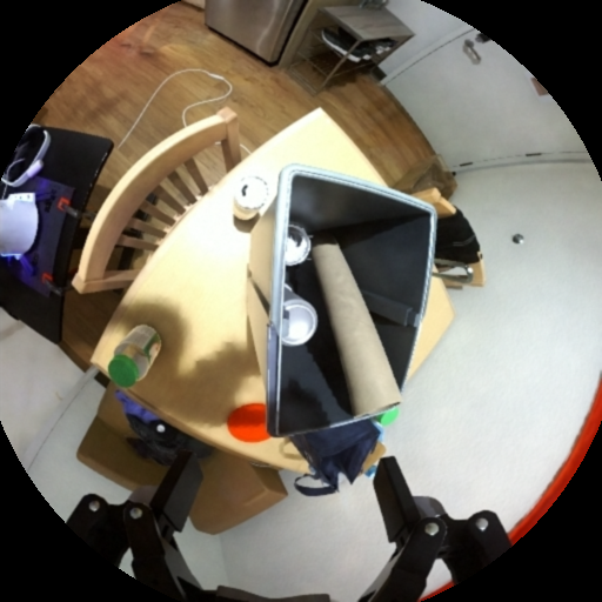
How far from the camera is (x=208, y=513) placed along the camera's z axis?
61.0cm

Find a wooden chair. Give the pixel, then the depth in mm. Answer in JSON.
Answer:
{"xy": [113, 219], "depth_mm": 291}

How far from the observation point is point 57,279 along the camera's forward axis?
339 mm

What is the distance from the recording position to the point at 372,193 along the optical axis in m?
0.151

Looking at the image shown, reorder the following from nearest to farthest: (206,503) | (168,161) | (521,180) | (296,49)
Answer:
(168,161), (206,503), (296,49), (521,180)

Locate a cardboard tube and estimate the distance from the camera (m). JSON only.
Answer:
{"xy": [350, 339], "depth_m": 0.214}

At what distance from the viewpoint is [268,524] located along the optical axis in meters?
0.637

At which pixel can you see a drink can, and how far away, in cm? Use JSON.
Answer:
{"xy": [252, 189], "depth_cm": 31.2}

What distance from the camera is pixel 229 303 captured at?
0.482 meters

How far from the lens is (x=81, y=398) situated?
2.449 feet

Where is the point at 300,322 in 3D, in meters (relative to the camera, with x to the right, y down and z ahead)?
(-0.001, 0.025, 0.255)

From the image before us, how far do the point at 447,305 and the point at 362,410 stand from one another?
75.8 centimetres

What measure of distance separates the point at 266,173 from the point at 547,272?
1.088 m

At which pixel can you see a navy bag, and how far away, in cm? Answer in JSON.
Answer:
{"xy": [327, 461], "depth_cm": 50.0}

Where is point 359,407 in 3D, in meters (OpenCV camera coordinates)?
(0.052, 0.094, 0.178)

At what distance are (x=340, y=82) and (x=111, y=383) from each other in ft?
7.711

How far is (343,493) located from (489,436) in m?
0.542

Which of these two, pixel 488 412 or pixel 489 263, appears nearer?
pixel 488 412

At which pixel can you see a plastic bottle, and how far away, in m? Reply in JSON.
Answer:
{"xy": [144, 355], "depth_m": 0.336}

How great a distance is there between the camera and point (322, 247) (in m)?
0.302

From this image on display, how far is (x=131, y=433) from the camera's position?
2.536ft

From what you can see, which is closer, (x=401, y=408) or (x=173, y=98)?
(x=401, y=408)
